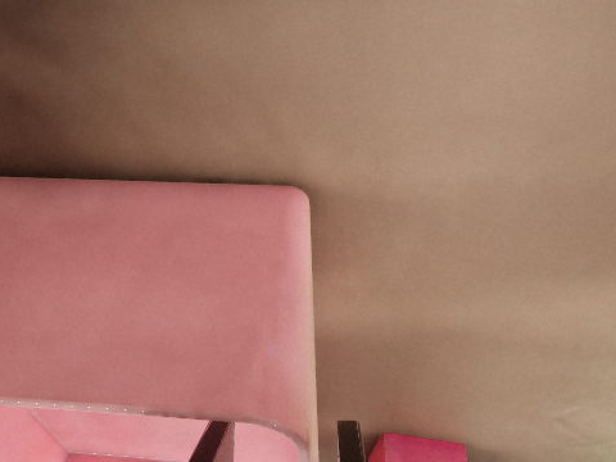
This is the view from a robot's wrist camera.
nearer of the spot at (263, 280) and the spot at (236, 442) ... the spot at (263, 280)
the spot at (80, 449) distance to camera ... 0.407 metres
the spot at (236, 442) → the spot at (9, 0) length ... 0.325 metres
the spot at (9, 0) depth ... 0.150 metres
